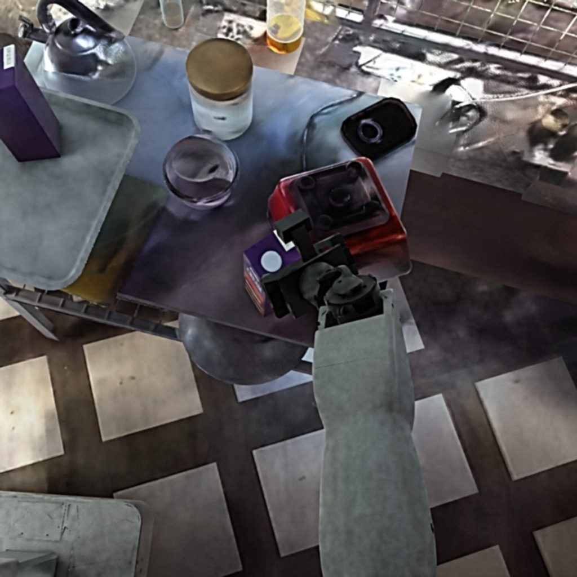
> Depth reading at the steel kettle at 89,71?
The depth is 4.0 feet.
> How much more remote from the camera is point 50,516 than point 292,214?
Around 2.2 feet, I think.
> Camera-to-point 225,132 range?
Around 4.1 feet.
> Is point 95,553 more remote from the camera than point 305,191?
yes
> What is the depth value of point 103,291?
About 3.8 feet.
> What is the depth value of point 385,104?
Its depth is about 4.3 feet.
